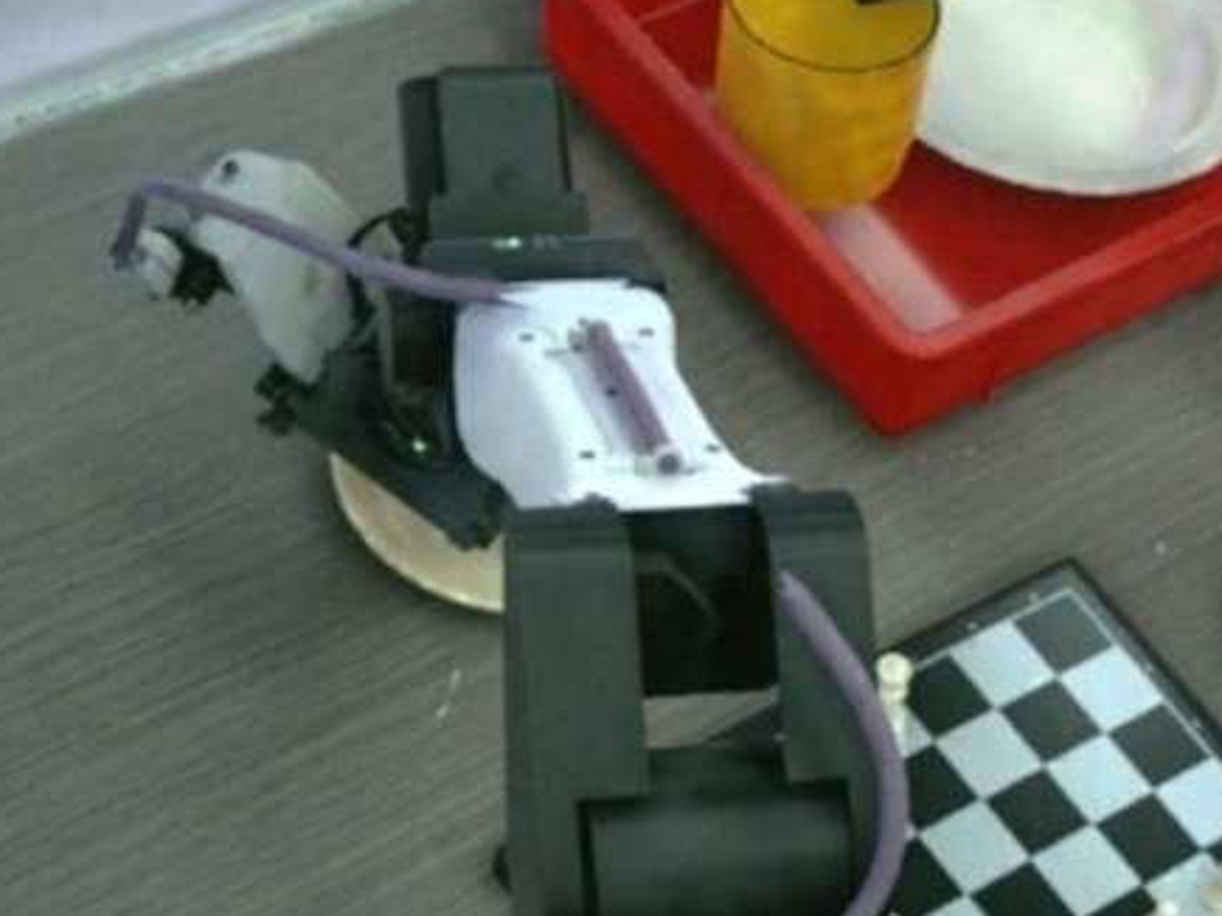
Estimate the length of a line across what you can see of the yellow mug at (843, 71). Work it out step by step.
True size: about 8.6 cm
Opposite edges: (722, 38), (924, 93)
Size in pixels = sqrt((924 - 722)^2 + (93 - 38)^2) = 209 px
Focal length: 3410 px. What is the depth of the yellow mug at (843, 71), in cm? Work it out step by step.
Distance = focal length * true size / size in pixels = 3410 * 8.6 / 209 = 140.3 cm
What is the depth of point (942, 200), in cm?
153.5
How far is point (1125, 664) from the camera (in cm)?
139.2
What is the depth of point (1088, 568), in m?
1.438
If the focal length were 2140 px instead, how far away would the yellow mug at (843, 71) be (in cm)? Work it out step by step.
Distance = focal length * true size / size in pixels = 2140 * 8.6 / 209 = 88.1 cm
